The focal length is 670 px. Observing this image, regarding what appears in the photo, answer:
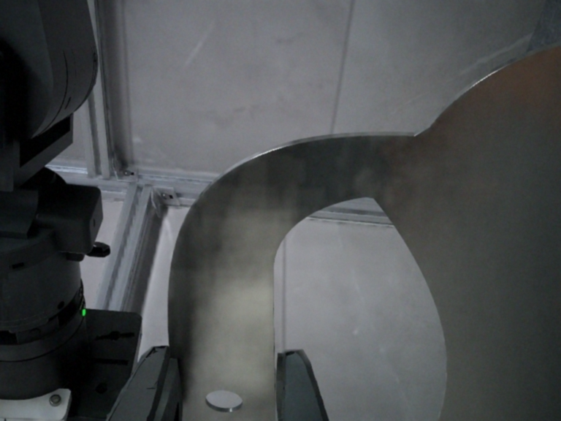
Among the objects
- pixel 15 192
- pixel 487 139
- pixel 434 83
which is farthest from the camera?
pixel 434 83

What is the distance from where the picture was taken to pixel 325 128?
2.772ft

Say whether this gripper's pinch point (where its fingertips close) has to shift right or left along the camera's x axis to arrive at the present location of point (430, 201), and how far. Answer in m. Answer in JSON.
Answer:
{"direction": "right", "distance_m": 0.032}

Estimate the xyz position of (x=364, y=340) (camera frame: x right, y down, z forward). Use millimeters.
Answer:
(95, 146, 758)

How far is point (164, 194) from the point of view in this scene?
2.855 feet

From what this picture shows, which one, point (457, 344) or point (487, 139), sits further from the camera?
point (457, 344)

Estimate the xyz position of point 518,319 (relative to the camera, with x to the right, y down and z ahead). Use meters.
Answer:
(0.039, 0.018, 0.111)

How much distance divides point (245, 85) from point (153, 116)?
0.125 metres

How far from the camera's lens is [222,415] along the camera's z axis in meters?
0.134

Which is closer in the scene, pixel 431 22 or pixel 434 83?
pixel 431 22

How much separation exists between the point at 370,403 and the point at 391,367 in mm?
55

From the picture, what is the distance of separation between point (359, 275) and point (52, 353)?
1.856 feet

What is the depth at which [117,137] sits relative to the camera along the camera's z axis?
33.85 inches

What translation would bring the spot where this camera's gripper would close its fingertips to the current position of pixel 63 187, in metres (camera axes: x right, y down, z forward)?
(-0.078, -0.040, 0.146)

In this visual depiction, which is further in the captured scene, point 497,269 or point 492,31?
point 492,31

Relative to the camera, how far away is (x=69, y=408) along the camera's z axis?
31.9 cm

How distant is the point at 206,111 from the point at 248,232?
0.745 m

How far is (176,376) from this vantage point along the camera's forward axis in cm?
12.0

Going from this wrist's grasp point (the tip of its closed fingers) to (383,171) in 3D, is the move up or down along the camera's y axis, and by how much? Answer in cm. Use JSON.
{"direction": "up", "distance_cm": 3.6}

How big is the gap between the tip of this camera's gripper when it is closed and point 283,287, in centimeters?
67.9

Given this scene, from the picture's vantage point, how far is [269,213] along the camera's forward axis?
0.325ft

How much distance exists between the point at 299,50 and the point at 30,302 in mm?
558

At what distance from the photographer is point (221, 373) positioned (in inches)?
4.91

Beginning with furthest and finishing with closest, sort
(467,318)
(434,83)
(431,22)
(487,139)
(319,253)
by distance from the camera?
1. (319,253)
2. (434,83)
3. (431,22)
4. (467,318)
5. (487,139)

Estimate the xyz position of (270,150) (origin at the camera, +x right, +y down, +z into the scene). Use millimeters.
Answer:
(-1, -8, 92)

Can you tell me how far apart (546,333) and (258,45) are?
0.692 meters

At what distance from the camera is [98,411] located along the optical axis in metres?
0.321
